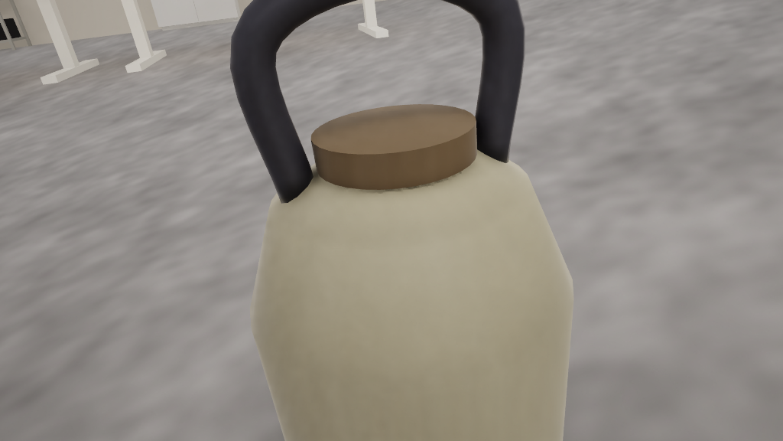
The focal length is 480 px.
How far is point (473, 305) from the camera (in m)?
0.178
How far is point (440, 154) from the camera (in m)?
0.185
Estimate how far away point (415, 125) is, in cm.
20.4
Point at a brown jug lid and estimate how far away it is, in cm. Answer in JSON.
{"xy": [362, 161], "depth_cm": 18.4}
